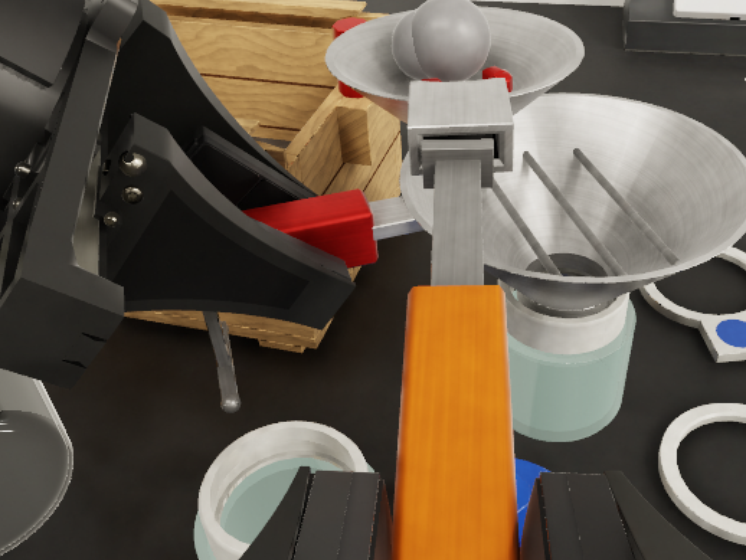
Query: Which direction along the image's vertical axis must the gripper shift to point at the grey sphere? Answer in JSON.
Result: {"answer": "up"}
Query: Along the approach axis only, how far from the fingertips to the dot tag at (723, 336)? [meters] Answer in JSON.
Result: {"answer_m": 0.218}
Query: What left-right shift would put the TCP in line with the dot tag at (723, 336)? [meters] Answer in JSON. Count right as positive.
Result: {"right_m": 0.111}
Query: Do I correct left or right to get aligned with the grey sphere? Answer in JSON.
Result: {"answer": "left"}
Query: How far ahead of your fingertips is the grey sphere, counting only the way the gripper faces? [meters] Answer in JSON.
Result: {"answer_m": 0.133}
